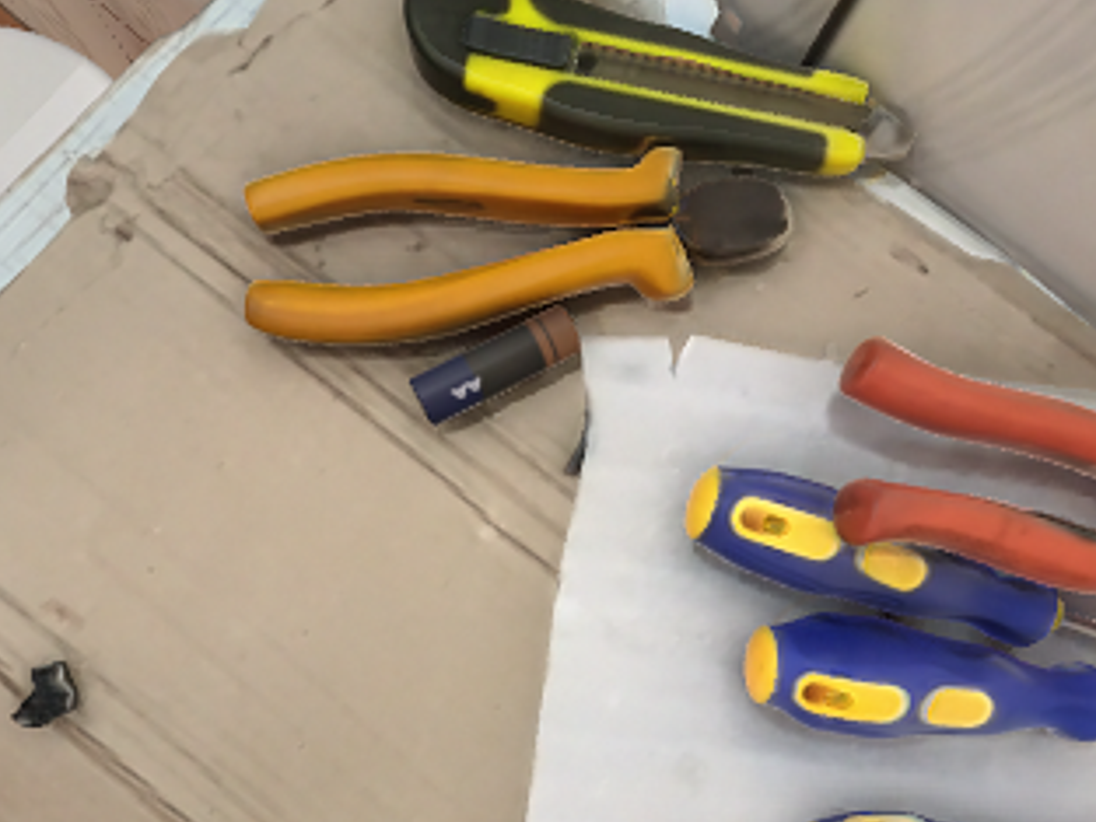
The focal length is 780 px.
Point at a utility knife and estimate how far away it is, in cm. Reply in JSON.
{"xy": [544, 54], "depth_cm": 23.2}
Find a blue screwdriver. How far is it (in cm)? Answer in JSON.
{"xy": [835, 648], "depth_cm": 20.5}
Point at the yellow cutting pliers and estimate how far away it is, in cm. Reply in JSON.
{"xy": [428, 187], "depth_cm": 22.6}
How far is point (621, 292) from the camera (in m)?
0.246
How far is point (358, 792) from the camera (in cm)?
21.8
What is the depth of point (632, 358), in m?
0.237
